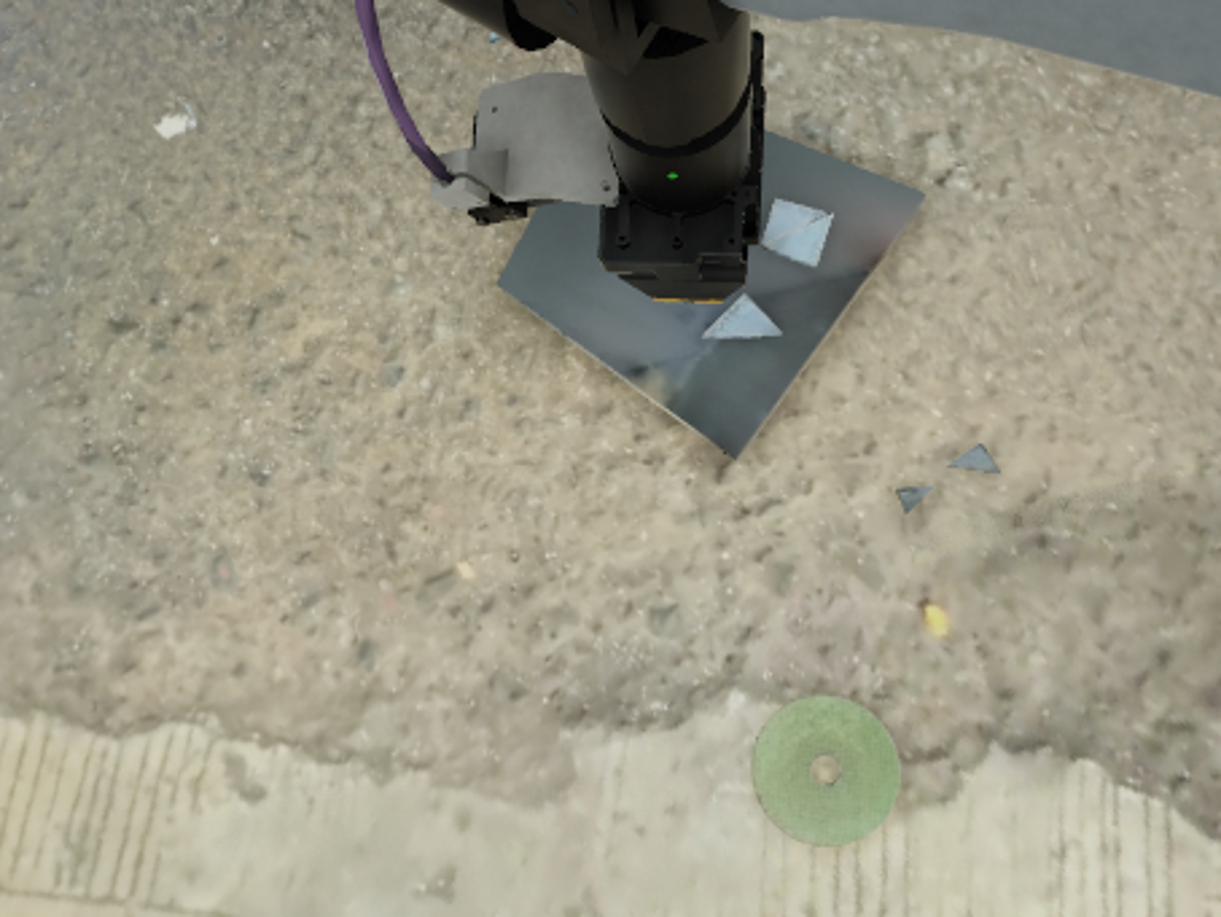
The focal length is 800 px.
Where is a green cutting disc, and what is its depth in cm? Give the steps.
Position in the image: (778, 751)
Endpoints: (771, 718), (879, 825)
Size in pixels = sqrt((879 - 771)**2 + (825 - 718)**2) = 152 px
Real size ~ 8.0 cm
Depth = focal length * real size / size in pixels = 800 * 8.0 / 152 = 42.1 cm
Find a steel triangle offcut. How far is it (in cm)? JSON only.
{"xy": [749, 318], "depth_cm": 44.3}
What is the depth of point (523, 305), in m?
0.459
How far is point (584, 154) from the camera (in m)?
0.332
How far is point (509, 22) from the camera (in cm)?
25.5
